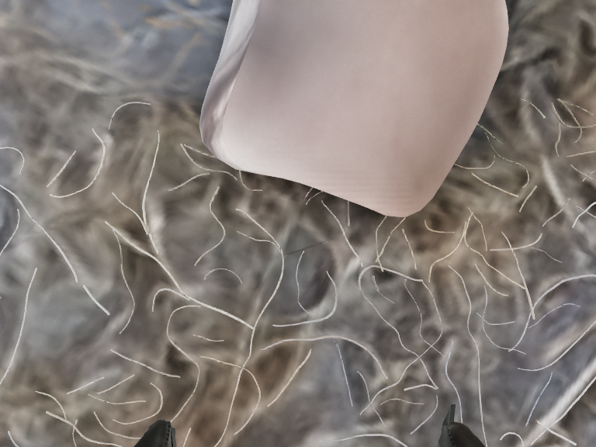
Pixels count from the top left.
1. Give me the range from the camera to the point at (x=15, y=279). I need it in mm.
227
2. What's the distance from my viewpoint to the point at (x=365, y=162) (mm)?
200
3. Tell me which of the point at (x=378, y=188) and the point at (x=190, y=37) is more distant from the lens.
point at (x=190, y=37)
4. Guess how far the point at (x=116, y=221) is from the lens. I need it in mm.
227
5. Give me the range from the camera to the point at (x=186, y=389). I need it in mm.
233
